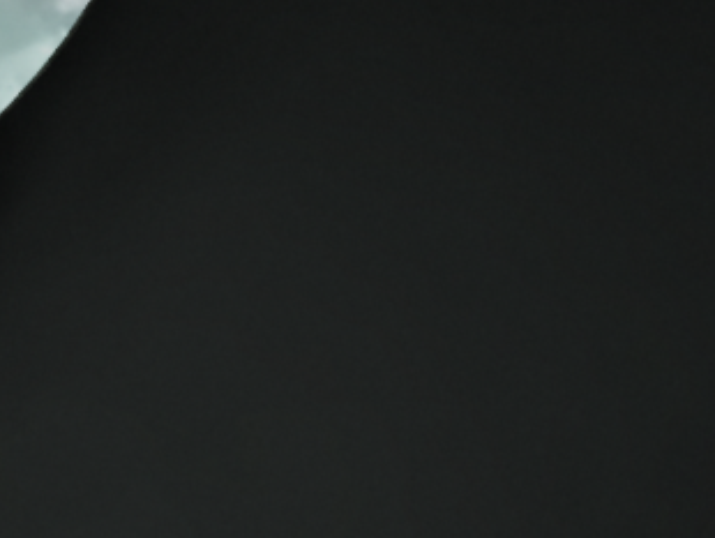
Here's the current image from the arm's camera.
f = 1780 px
Camera-to-point column 384, row 42 range, in cm? Answer in a sentence. Point column 384, row 42 sits 28.1 cm from the camera.
What's the length of the vector from point column 409, row 504 to point column 665, row 513, in cm? Answer in a sentence. The distance of point column 409, row 504 from point column 665, row 513 is about 4.7 cm.
What is the direct line distance between point column 711, row 225 and point column 540, row 151, in cm? Answer in a sentence. The 3D distance between point column 711, row 225 and point column 540, row 151 comes to 3.2 cm.
distance point column 672, row 296 and point column 384, row 42
(Unit: cm) Answer in a sentence. The distance separating point column 672, row 296 and point column 384, row 42 is roughly 6.7 cm.
Distance of point column 665, row 513 from the lens, in cm? Answer in a sentence. The distance from the camera to point column 665, row 513 comes out to 32.6 cm.
